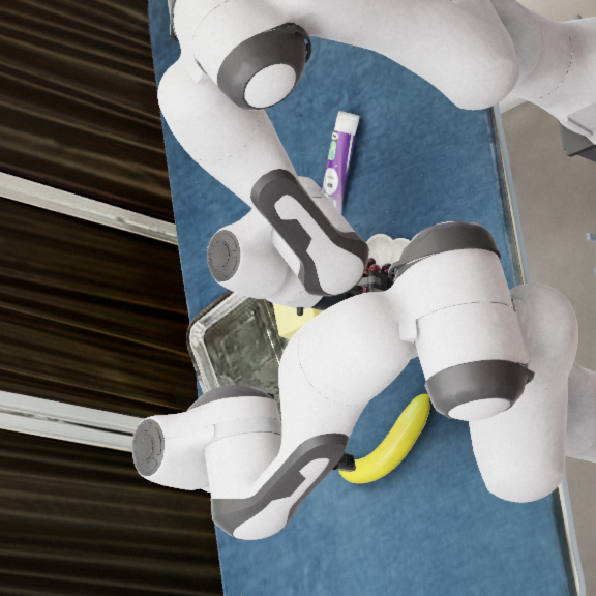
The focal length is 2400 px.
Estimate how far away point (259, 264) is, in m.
3.178
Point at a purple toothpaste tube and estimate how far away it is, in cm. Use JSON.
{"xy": [338, 175], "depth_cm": 355.7}
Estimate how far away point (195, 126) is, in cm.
291.9
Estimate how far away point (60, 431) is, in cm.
357.5
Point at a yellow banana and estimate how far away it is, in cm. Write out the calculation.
Pixel: (395, 447)
Edge pixels: (352, 483), (429, 409)
Span in the image = sqrt((429 - 352)^2 + (483 - 409)^2) = 107 px
Actual span ≈ 16.0 cm
Distance = focal length * actual span / span in the image = 2400 * 16.0 / 107 = 358.9 cm
